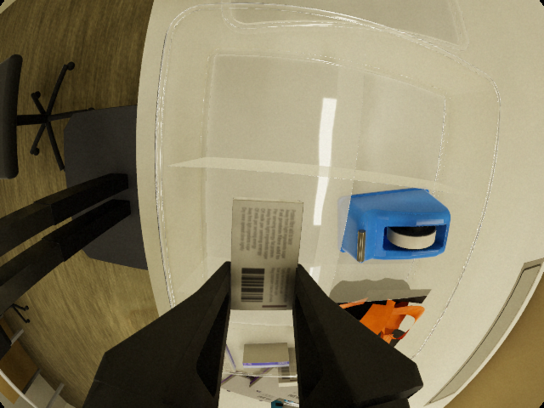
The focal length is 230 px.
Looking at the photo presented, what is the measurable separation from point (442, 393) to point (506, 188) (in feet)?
1.978

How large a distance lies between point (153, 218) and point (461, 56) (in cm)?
36.2

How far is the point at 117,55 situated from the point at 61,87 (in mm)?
423

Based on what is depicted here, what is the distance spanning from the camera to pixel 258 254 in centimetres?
9.9

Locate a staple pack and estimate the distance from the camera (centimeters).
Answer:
(252, 262), 9.9 centimeters

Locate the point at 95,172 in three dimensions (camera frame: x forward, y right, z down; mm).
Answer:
(668, -642, -116)

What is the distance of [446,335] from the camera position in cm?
27.0

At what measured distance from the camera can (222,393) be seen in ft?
0.962

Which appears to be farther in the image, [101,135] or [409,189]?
[101,135]

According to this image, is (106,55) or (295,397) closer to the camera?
(295,397)

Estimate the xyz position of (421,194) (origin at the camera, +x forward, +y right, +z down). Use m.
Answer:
(0.179, 0.135, -0.009)

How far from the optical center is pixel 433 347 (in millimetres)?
277

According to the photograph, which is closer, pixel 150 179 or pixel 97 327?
pixel 150 179

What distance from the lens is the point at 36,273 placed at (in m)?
0.287

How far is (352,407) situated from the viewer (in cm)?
3.4

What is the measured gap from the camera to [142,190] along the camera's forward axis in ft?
0.627

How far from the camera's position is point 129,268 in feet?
3.527

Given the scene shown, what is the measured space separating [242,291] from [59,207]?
543 mm
